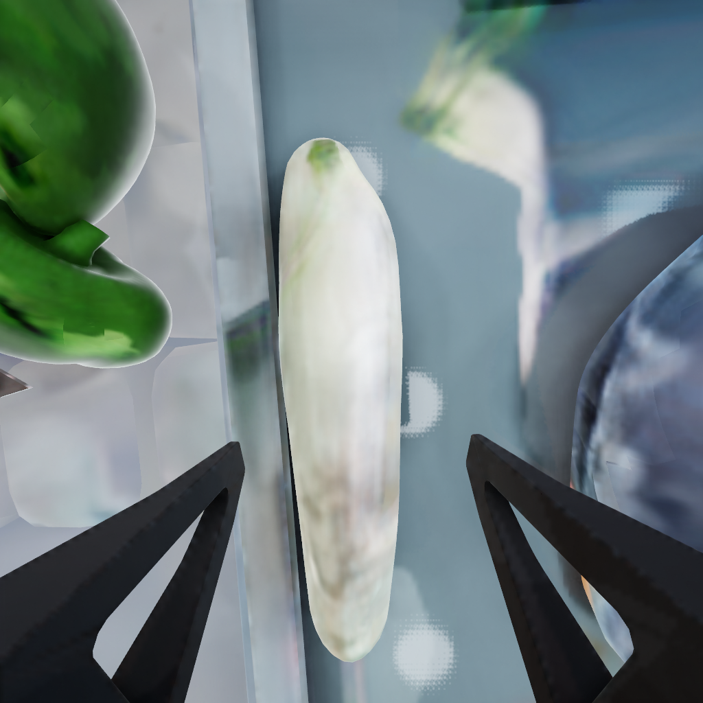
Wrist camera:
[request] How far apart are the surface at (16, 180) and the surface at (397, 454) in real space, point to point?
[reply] ~16.8 cm
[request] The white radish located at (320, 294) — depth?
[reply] ~14.1 cm
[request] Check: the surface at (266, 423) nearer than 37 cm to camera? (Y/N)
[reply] Y
